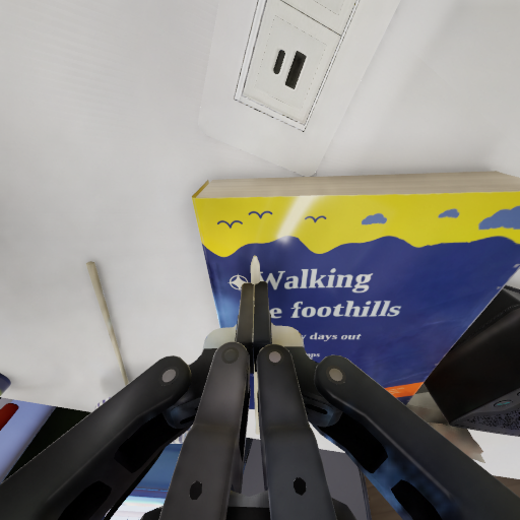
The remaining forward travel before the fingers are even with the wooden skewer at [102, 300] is 58 mm.
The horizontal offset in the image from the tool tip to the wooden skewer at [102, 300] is 145 mm to the left.
